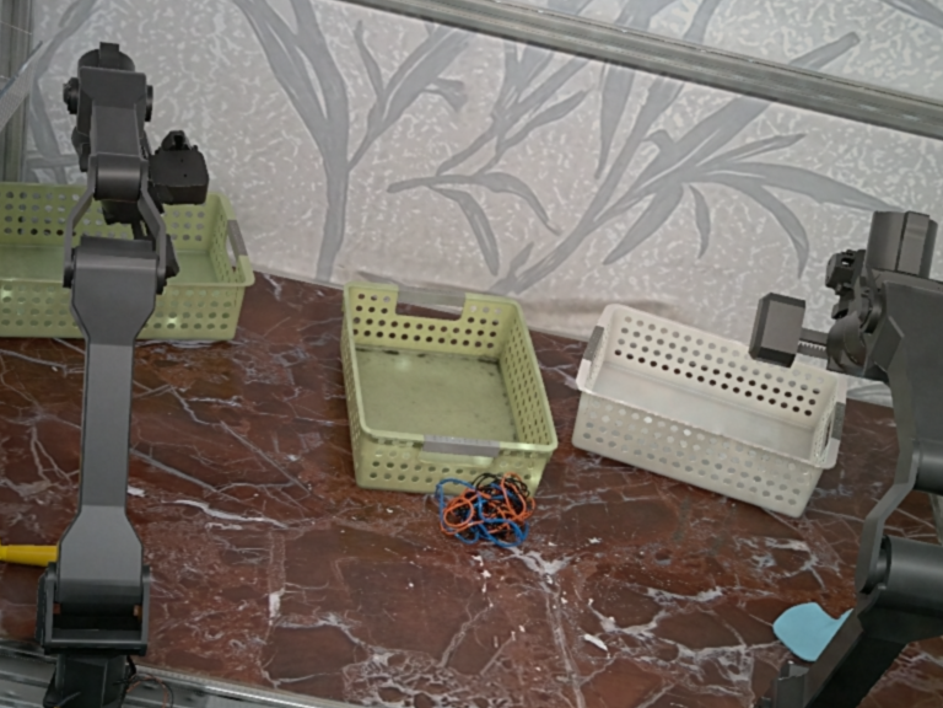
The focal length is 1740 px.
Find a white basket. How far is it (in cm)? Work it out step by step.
Location: (625, 400)
Endpoints: (579, 369), (837, 452)
Apparent size = √((837 - 579)² + (452 - 369)²) = 271 px
Real size ≈ 29.7 cm
Depth = focal length · real size / apparent size = 1740 · 29.7 / 271 = 190.7 cm
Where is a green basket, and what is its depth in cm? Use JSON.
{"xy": [9, 271], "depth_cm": 200.2}
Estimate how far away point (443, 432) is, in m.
1.926
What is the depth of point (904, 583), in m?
1.259
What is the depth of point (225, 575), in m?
1.664
